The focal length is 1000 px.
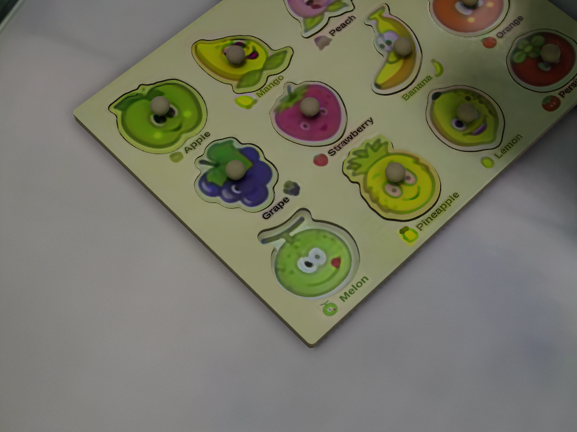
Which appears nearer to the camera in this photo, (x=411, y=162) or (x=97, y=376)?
(x=97, y=376)

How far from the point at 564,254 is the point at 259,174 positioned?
0.196 meters

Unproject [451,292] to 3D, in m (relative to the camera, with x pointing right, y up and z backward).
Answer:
(0.099, -0.046, -0.607)

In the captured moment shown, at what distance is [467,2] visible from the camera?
2.255 ft

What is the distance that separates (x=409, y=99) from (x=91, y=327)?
0.830 ft

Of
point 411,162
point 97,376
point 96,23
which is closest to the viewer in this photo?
point 97,376

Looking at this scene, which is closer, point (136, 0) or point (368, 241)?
point (368, 241)

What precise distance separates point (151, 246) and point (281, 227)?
81mm

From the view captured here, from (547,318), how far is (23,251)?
32.1 cm

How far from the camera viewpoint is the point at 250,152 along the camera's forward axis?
25.22 inches

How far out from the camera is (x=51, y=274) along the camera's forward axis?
23.99 inches

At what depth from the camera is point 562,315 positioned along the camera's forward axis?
60.1cm

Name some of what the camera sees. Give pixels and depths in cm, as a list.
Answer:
- fruit puzzle board (307, 256): 61.3 cm

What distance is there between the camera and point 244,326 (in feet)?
1.953

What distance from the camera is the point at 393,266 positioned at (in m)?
0.606

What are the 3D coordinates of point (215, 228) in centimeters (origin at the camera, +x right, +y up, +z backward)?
(-4.5, -0.7, -61.7)

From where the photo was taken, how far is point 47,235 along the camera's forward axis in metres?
0.621

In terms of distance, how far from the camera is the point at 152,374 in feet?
1.907
